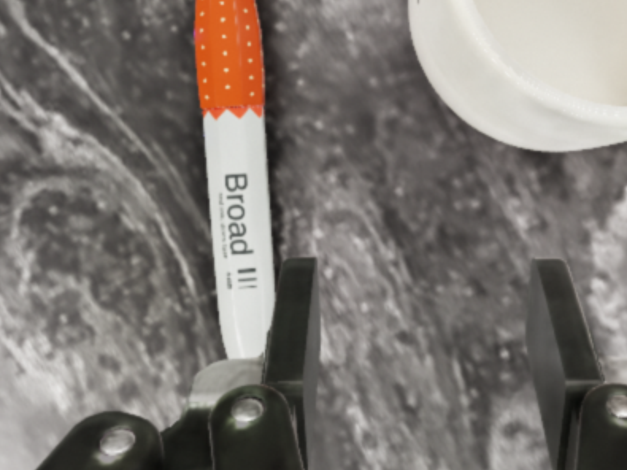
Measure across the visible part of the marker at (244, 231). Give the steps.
True span ≈ 2.0 cm
Edge pixels: (212, 234), (271, 230)
Span in the image = √((271 - 212)² + (234 - 230)²) = 59 px
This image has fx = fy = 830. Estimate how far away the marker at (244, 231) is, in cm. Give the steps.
Depth = focal length × true span / span in the image = 830 × 2.0 / 59 = 28.1 cm
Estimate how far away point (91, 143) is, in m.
0.29
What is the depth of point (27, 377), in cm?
29.2
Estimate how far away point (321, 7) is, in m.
0.29
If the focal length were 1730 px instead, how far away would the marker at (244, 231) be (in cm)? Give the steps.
Depth = focal length × true span / span in the image = 1730 × 2.0 / 59 = 58.6 cm
